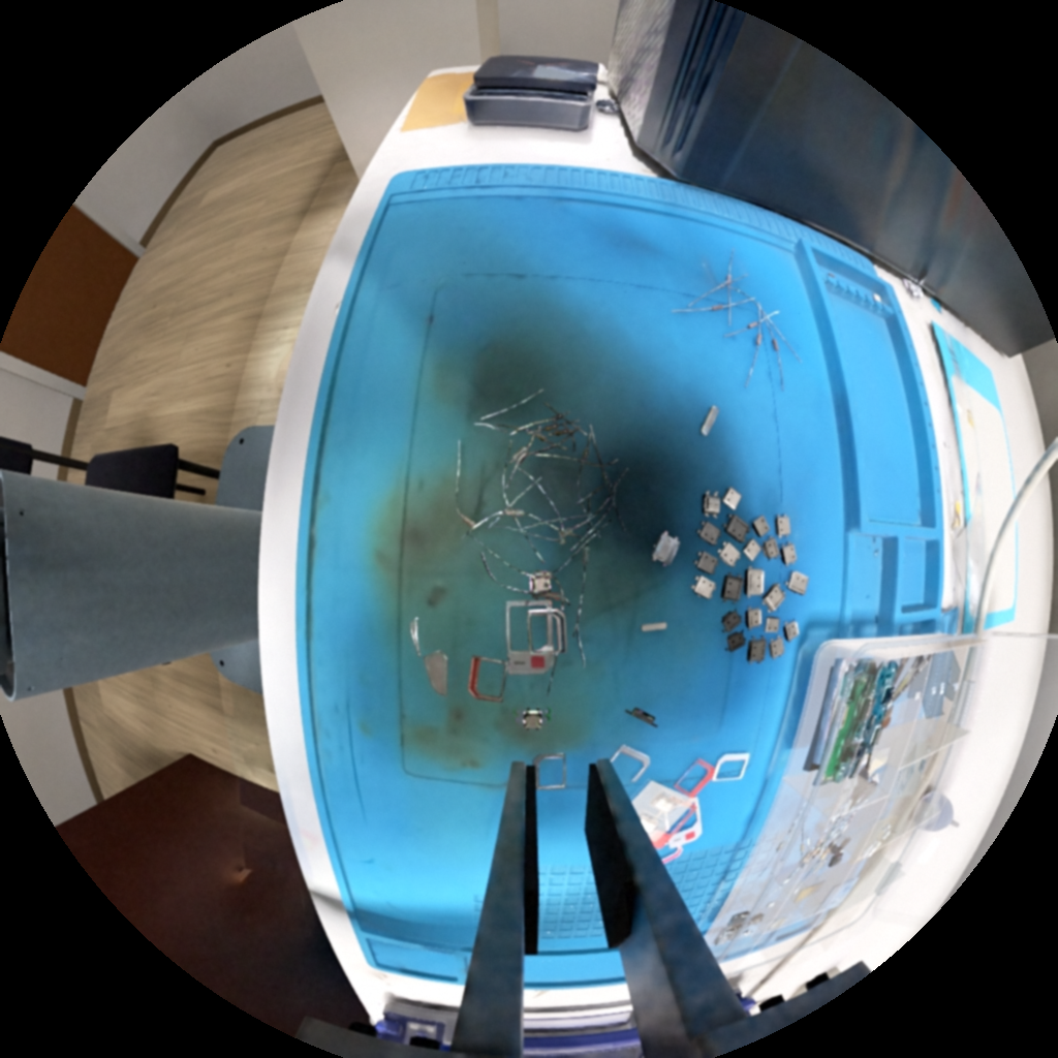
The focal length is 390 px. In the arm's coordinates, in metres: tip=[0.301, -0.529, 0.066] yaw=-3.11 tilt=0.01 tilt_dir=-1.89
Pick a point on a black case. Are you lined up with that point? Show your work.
Black case: at (558, 96)
Where the gripper would land: (555, 766)
Gap right in the image ≈ 0.009 m
Gap up in the image ≈ 0.344 m
Image right, in the arm's axes = (cos(yaw), sin(yaw)) = (cos(-3.11), sin(-3.11)) = (-1.000, -0.032)
Image up, in the arm's axes = (-sin(yaw), cos(yaw)) = (0.032, -1.000)
Move = gap right × image right + gap up × image up = 0.009 × (-1.000, -0.032) + 0.344 × (0.032, -1.000) = (0.002, -0.344) m
New position = tip + move = (0.301, -0.529) + (0.002, -0.344) = (0.303, -0.873) m
Distance to move = √(0.002² + (-0.344)²) = 0.344 m
Lined up (within 0.02 m)? 0.344 ≥ 0.02, so no
